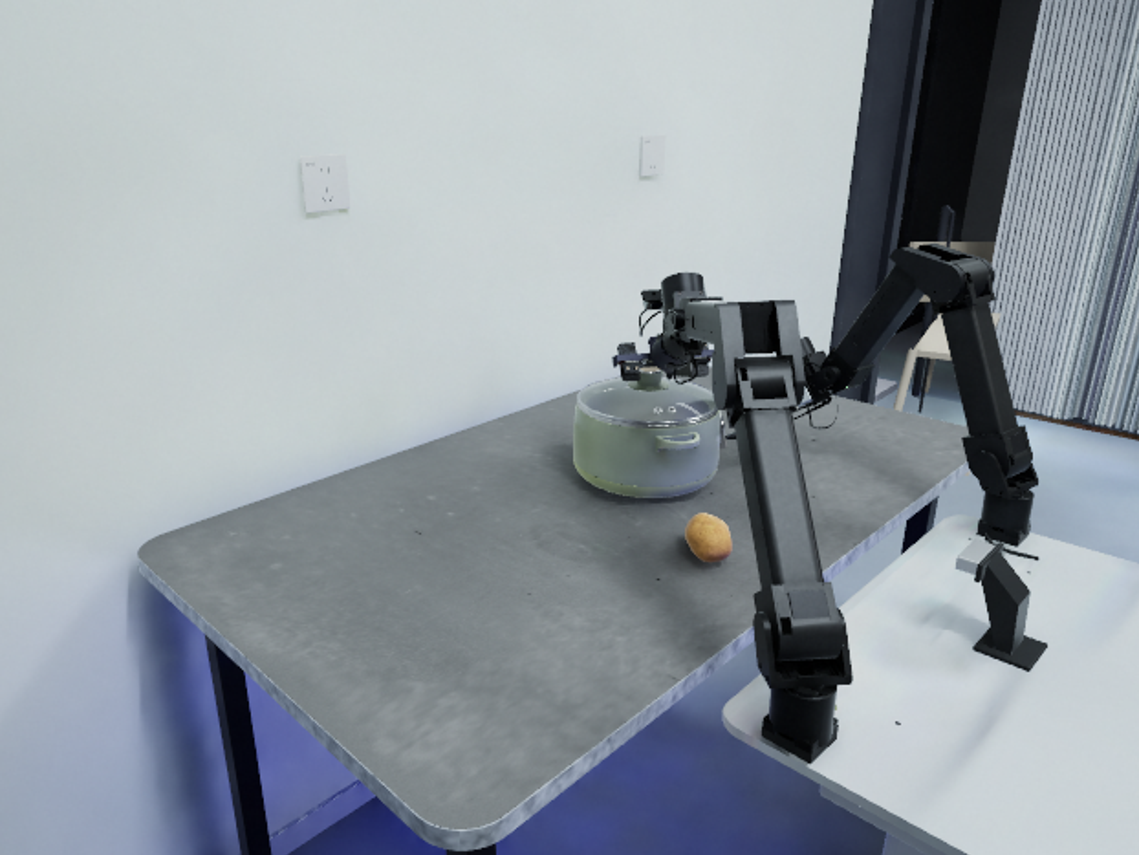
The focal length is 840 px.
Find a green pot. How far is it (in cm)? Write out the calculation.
Pixel: (687, 451)
Opposite edges: (573, 447), (719, 456)
Span in the image = sqrt((719 - 573)^2 + (456 - 447)^2) = 146 px
Actual span ≈ 23.9 cm
Depth = focal length * actual span / span in the image = 840 * 23.9 / 146 = 137.5 cm
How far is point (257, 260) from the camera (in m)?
1.30
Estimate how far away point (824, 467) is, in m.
1.48
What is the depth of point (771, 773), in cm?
180.7
